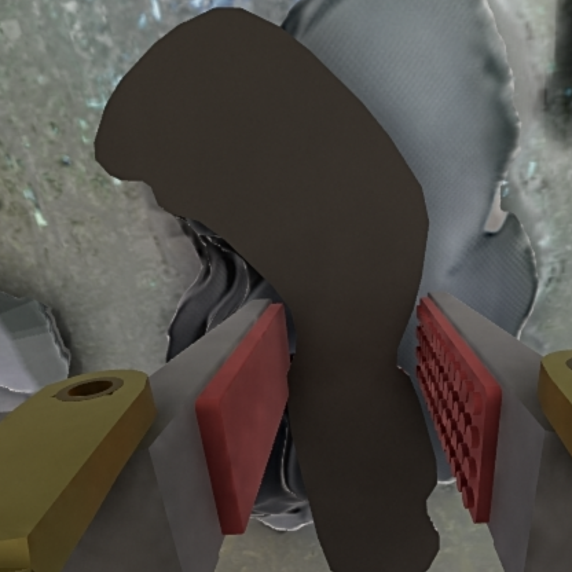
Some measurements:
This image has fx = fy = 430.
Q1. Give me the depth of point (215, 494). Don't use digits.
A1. Two inches

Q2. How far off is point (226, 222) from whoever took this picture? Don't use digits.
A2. Four inches

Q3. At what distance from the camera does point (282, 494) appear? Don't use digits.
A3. Six inches

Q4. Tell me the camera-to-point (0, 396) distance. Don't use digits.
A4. Seven inches

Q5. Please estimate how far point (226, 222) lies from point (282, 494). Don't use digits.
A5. Four inches

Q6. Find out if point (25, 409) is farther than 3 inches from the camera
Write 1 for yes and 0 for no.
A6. 0

